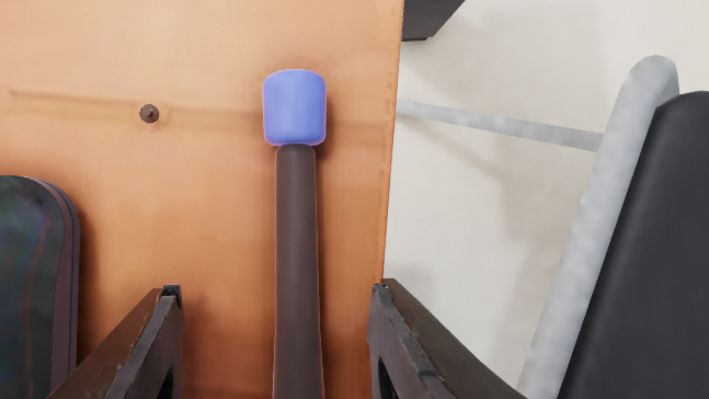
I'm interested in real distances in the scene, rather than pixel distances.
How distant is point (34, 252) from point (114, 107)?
34 mm

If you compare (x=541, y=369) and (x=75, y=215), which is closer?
(x=75, y=215)

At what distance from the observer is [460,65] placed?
0.580 m

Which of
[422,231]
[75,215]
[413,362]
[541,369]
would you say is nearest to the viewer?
[413,362]

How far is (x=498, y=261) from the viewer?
0.581m

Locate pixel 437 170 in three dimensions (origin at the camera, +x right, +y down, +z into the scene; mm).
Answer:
(85, -32, 574)

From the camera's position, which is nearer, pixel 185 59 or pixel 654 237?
pixel 185 59

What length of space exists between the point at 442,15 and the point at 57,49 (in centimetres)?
44.0

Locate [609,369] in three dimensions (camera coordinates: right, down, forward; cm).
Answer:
(9.3, 6.3, 21.5)

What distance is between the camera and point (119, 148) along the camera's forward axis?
0.104m

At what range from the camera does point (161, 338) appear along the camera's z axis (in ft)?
0.258

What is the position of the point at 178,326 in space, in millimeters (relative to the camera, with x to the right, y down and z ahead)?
(-32, 23, 92)

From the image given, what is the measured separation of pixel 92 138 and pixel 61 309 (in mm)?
36

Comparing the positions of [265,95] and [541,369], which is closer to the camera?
[265,95]

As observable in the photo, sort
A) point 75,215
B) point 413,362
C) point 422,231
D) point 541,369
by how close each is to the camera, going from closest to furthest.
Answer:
point 413,362 < point 75,215 < point 541,369 < point 422,231

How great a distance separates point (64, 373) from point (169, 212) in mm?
37

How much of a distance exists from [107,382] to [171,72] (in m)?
0.067

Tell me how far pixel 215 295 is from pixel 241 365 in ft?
0.050

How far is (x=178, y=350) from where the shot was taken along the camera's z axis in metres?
0.091

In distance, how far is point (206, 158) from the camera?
0.107m

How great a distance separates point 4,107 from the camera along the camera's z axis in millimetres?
101

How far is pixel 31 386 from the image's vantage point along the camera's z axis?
0.283 feet

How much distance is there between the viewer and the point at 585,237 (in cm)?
21.9
